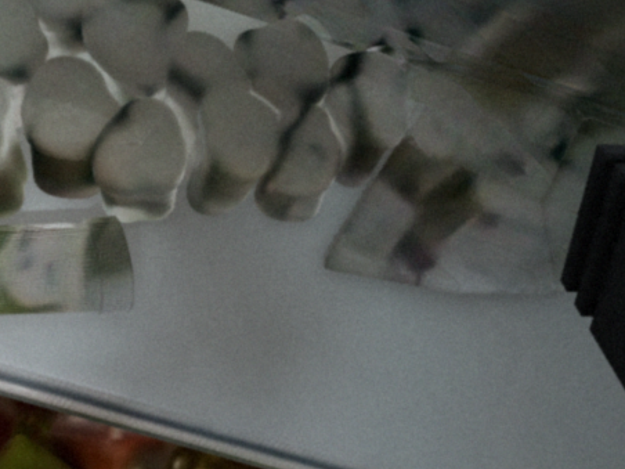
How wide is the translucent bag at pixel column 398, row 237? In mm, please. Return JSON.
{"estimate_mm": 125}
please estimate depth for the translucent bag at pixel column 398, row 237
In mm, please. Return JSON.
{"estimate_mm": 466}
